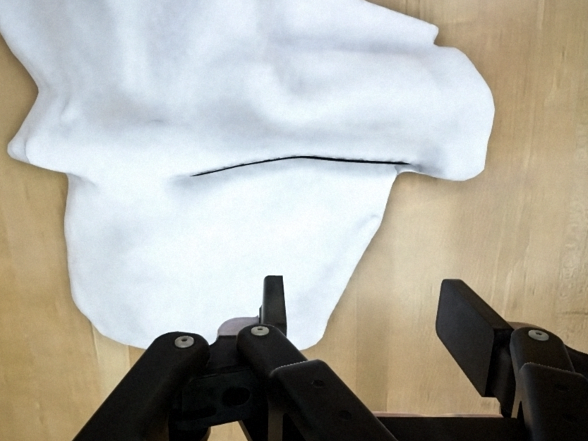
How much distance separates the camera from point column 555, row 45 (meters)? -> 0.32 m
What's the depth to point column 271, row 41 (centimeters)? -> 26 cm
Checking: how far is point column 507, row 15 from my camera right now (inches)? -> 12 in
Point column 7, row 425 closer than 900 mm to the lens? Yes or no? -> Yes
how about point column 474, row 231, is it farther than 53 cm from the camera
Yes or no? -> No
